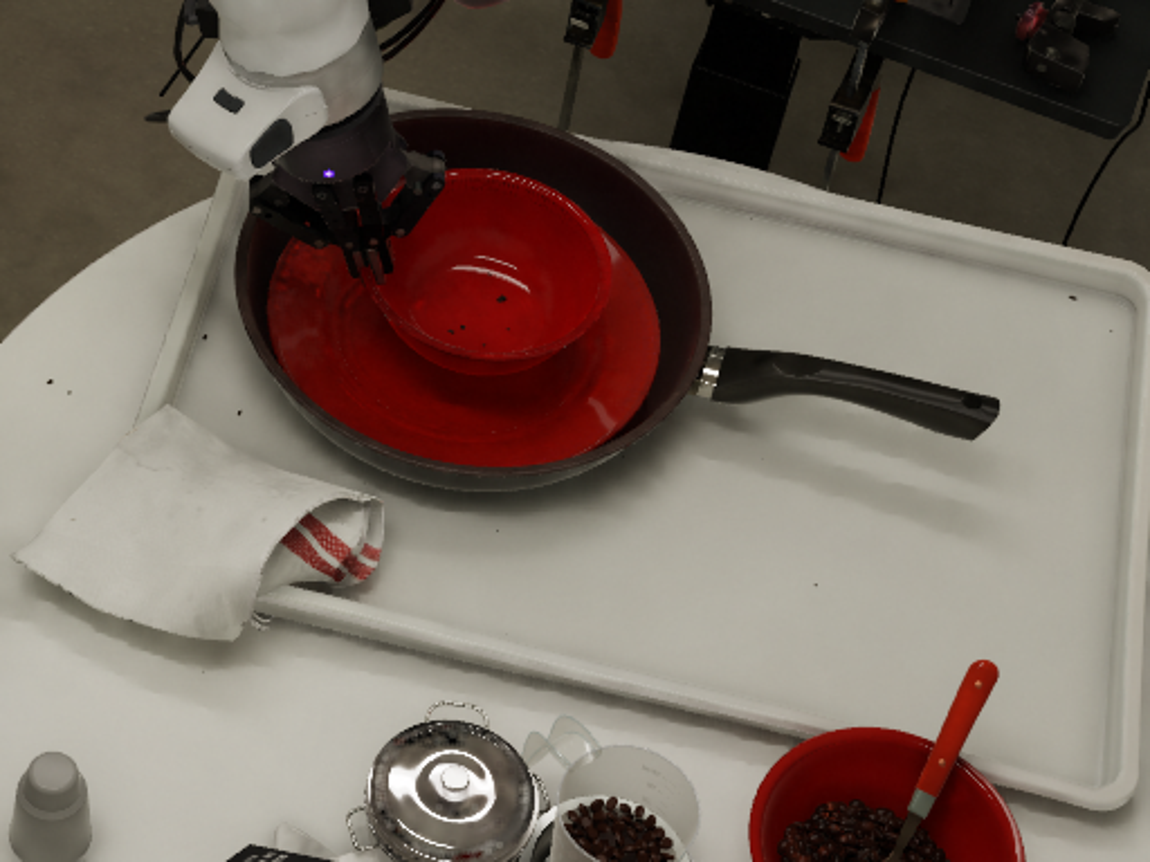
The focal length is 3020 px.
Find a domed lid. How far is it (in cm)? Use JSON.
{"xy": [436, 786], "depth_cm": 172.4}
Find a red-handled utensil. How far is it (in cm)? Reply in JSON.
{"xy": [946, 753], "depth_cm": 177.3}
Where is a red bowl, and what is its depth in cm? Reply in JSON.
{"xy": [510, 257], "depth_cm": 199.3}
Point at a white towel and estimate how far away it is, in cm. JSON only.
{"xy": [183, 551], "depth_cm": 179.1}
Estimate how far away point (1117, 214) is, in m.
3.179
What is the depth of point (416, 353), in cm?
197.0
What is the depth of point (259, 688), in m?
1.807
